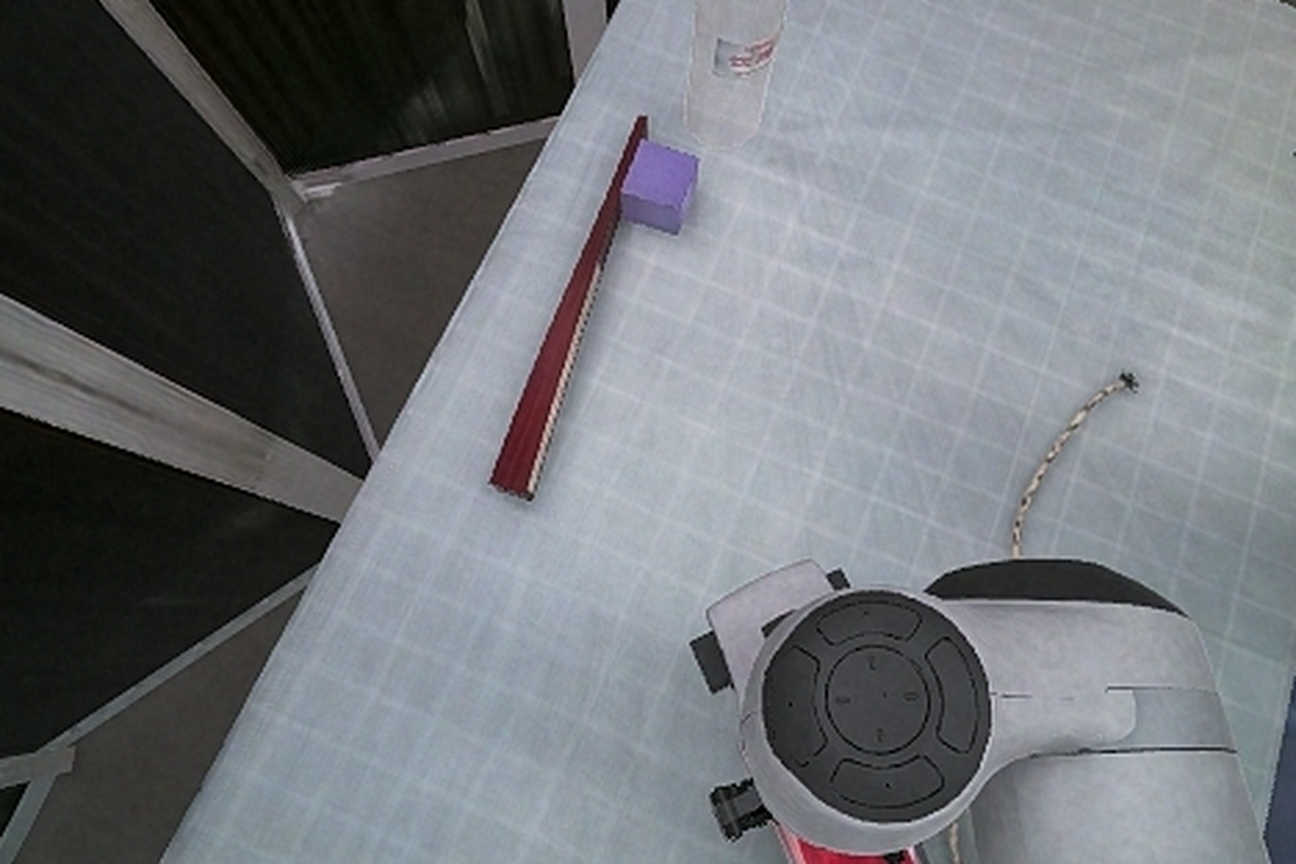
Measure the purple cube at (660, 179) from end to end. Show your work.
True span ≈ 6.9 cm
Opposite edges: (645, 227), (671, 149)
Span in the image = sqrt((671 - 645)^2 + (227 - 149)^2) = 82 px
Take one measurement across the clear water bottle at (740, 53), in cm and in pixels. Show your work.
True span ≈ 6.1 cm
Opposite edges: (692, 43), (772, 61)
Span in the image = sqrt((772 - 692)^2 + (61 - 43)^2) = 82 px
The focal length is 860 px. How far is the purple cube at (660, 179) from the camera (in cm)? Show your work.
Depth = focal length * true span / span in the image = 860 * 6.9 / 82 = 72.4 cm
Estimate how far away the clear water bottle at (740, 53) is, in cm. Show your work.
Depth = focal length * true span / span in the image = 860 * 6.1 / 82 = 64.0 cm
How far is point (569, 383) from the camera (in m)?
0.69
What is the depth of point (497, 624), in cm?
63.8
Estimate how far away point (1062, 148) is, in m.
0.78
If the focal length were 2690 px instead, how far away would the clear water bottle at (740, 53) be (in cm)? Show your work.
Depth = focal length * true span / span in the image = 2690 * 6.1 / 82 = 200.1 cm
